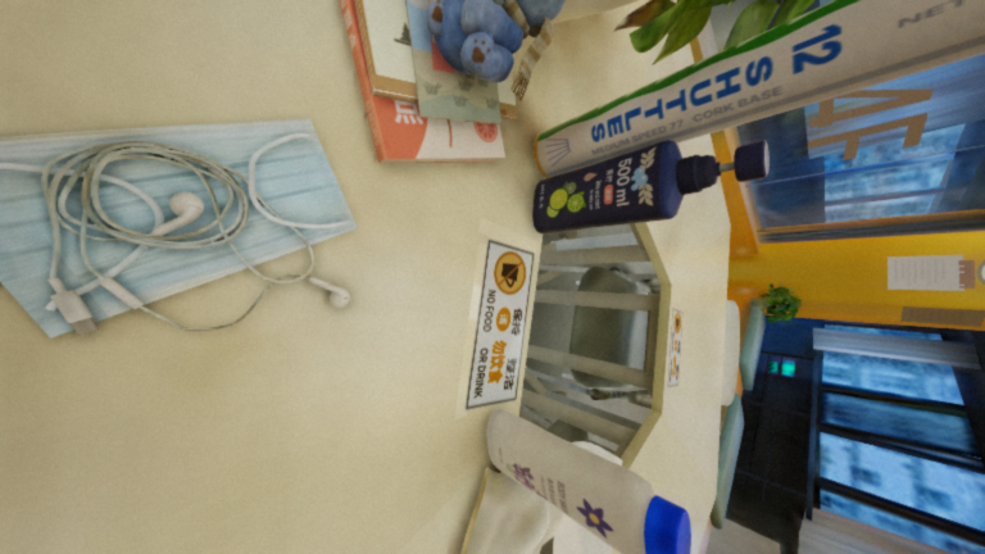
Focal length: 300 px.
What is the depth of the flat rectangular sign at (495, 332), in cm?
37.1
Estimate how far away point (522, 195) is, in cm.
40.7
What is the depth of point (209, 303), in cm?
20.3
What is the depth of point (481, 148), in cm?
33.6
